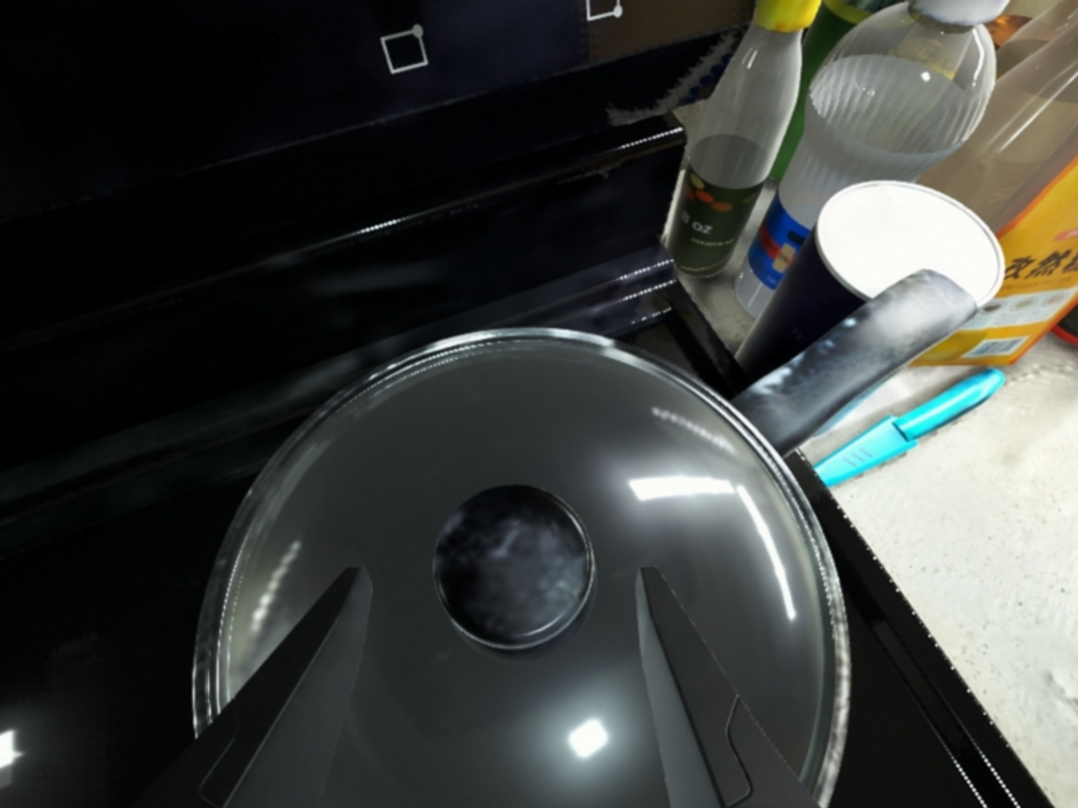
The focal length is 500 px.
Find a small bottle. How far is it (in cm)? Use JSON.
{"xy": [763, 83], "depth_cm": 27.4}
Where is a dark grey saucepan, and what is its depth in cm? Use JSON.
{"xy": [912, 308], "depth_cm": 19.0}
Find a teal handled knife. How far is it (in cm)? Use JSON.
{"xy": [873, 442], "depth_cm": 33.3}
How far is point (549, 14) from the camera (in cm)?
17.3
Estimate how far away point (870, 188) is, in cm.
25.6
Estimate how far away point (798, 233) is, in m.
0.31
